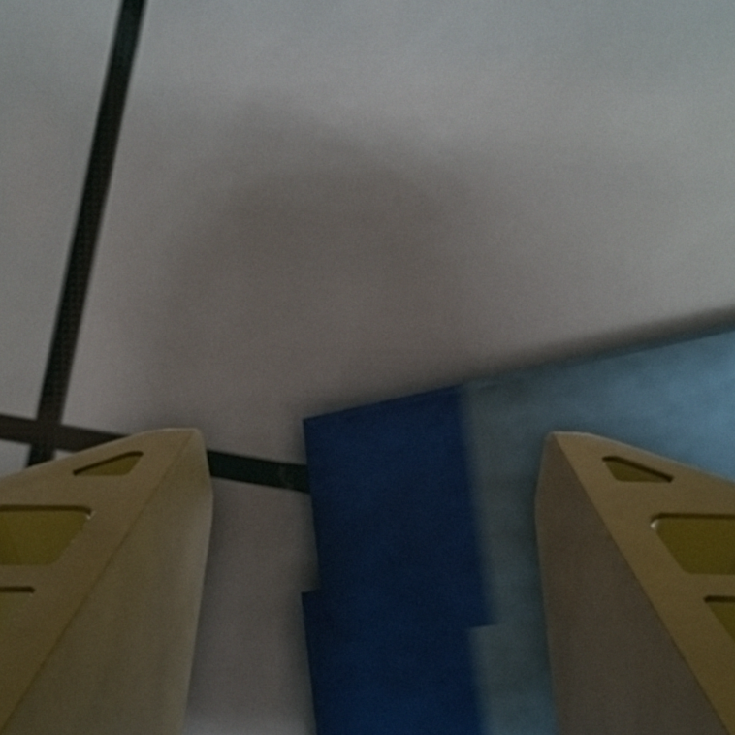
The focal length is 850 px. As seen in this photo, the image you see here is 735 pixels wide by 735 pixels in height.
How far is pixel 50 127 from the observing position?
0.414 feet

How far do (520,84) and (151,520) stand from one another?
3.37 inches

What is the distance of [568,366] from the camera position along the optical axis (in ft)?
0.385

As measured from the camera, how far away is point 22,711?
0.164 feet

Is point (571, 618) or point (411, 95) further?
point (411, 95)

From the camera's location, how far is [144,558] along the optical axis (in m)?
0.074

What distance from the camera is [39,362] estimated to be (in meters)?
0.123

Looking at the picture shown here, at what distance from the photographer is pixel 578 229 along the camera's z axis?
124 mm

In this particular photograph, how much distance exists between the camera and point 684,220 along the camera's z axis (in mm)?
123

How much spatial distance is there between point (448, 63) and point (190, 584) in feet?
0.273

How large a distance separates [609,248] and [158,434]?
0.232 ft

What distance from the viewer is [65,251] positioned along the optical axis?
0.409 ft

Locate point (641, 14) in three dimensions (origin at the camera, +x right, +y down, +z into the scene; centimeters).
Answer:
(4.1, -5.3, 12.6)

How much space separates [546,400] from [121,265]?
6.4 centimetres

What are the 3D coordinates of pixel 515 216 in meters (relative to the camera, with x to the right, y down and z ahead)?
(0.022, -0.022, 0.124)

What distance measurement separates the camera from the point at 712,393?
11.6cm

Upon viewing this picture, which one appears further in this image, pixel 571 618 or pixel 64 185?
pixel 64 185

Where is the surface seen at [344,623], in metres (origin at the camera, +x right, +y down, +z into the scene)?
(-0.003, 0.034, 0.114)

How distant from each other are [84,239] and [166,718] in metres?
0.071

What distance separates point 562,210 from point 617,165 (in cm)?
1.1

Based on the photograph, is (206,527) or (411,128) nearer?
(206,527)
